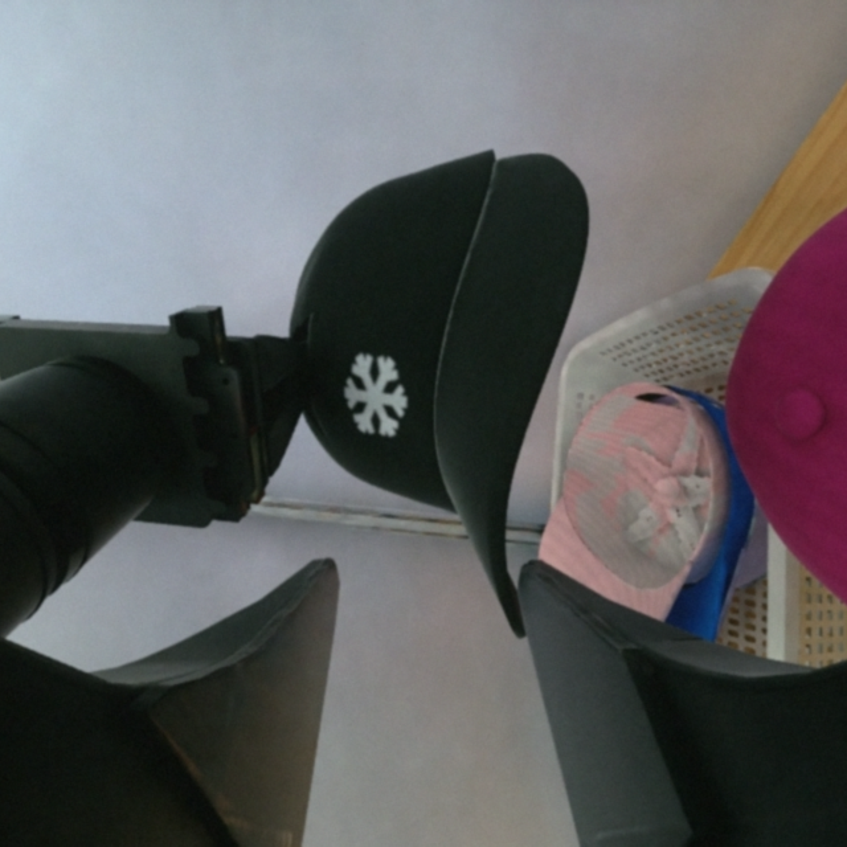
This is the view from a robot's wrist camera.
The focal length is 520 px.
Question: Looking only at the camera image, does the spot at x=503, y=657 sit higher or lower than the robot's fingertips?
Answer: Lower

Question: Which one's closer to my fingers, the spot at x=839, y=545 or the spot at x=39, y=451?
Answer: The spot at x=39, y=451

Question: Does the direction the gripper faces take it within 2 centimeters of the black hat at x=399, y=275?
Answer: No

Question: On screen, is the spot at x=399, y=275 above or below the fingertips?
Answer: Above

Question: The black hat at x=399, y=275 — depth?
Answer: 19.9 centimeters

